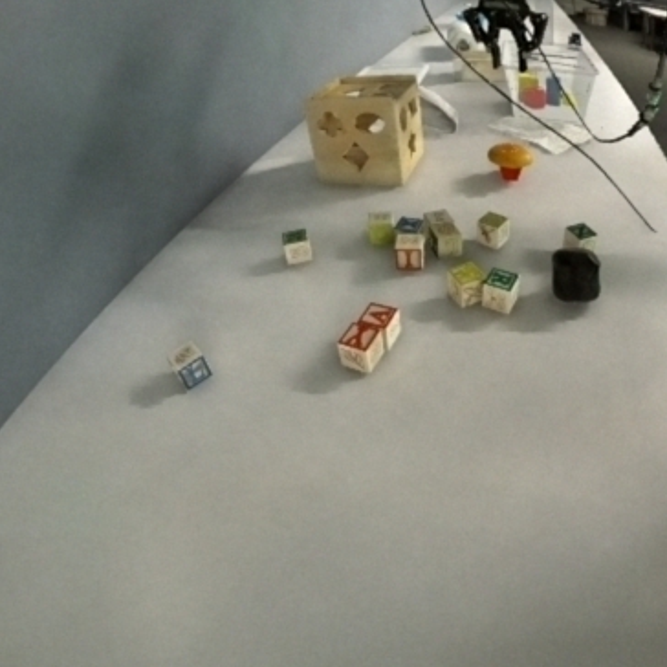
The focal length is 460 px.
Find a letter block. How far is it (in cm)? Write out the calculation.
Location: (363, 339)
Edges: (353, 368), (367, 326)
Apparent size = sqrt((367 - 353)^2 + (368 - 326)^2) = 44 px
Physical size: about 4.0 cm
Depth = focal length * physical size / apparent size = 460 * 4.0 / 44 = 41.8 cm
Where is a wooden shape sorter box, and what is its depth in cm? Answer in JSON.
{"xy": [391, 153], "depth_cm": 63.1}
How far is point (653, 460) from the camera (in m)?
0.28
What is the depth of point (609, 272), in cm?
44.0
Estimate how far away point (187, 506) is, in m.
0.35
